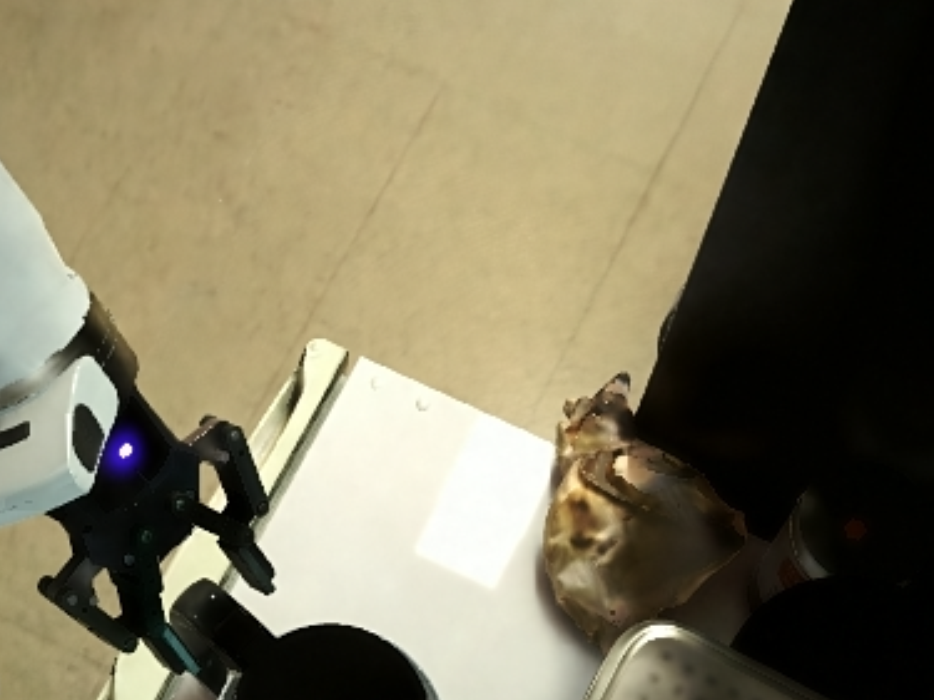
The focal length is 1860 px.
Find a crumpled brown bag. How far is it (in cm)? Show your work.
Pixel: (673, 534)
Opposite edges: (555, 444), (684, 601)
Apparent size = sqrt((684 - 555)**2 + (601 - 444)**2) = 203 px
True size ~ 14.6 cm
Depth = focal length * true size / apparent size = 1860 * 14.6 / 203 = 133.8 cm
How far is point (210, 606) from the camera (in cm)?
113.8
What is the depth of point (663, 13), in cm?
251.0
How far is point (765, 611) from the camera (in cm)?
113.7
